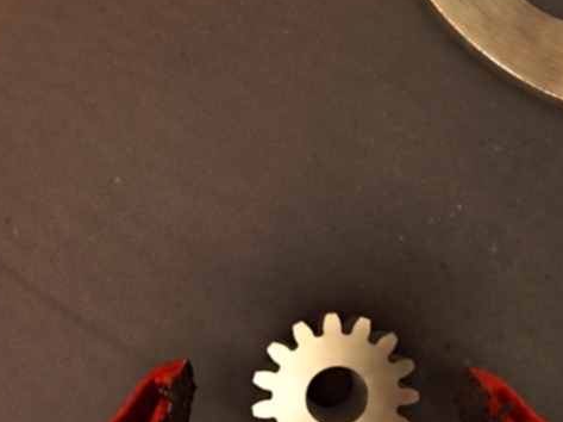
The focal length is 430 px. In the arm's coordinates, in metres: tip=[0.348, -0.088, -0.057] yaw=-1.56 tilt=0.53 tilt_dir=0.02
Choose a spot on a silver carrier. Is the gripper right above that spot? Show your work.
Silver carrier: pixel (501, 26)
Going straight down, the gripper lands at: (322, 377)
Offset right in the image ≈ 0.069 m
Offset up in the image ≈ 0.128 m
Image right, in the arm's axes = (cos(yaw), sin(yaw)) = (cos(-1.56), sin(-1.56)) = (0.011, -1.000)
Image up, in the arm's axes = (-sin(yaw), cos(yaw)) = (1.000, 0.011)
Move = offset right × image right + offset up × image up = 0.069 × (0.011, -1.000) + 0.128 × (1.000, 0.011) = (0.129, -0.068) m
Goal = tip + move = (0.348, -0.088) + (0.129, -0.068) = (0.477, -0.156) m
Distance to move = √(0.129² + (-0.068)²) = 0.146 m
Lined up (within 0.02 m)? 0.146 ≥ 0.02, so no
